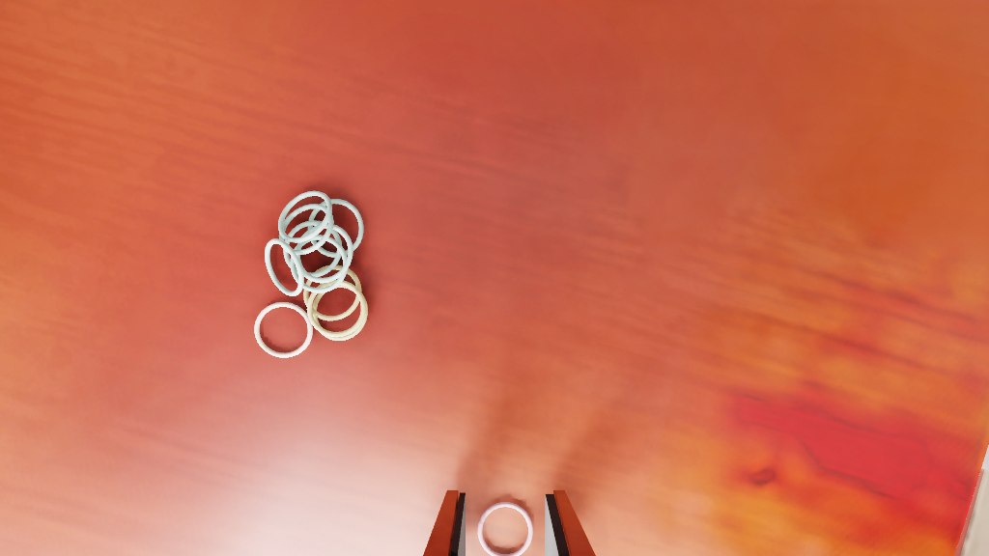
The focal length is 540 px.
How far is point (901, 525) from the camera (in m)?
0.20
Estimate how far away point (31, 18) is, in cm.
19.5
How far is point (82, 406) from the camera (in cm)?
19.7
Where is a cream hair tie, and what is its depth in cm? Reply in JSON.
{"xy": [362, 307], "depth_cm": 18.9}
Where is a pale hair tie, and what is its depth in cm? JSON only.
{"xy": [291, 305], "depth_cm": 19.4}
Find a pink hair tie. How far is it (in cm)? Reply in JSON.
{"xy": [530, 524], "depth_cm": 19.6}
